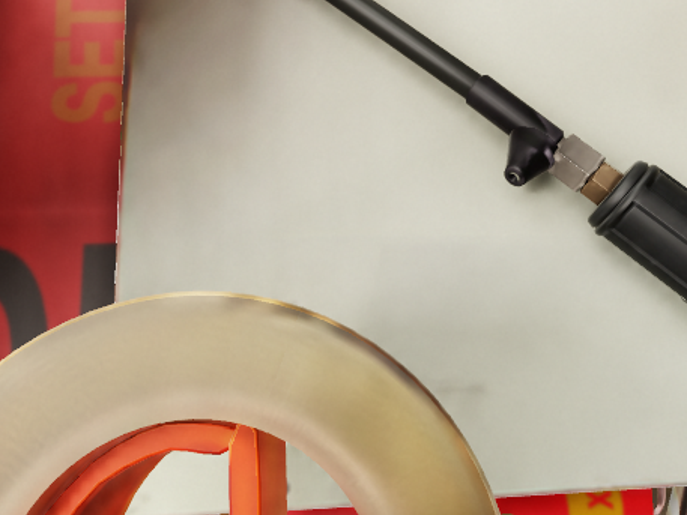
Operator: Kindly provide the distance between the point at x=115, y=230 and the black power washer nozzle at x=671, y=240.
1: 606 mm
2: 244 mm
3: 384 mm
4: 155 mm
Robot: 2
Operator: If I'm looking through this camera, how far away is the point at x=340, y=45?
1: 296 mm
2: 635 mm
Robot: 1
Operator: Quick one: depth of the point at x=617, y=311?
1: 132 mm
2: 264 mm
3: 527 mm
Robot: 2
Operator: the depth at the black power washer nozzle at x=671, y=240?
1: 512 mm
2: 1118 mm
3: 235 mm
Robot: 3
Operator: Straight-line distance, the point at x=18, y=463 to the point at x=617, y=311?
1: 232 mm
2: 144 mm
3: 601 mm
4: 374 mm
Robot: 1
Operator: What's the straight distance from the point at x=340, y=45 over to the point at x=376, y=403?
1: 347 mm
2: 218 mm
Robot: 2
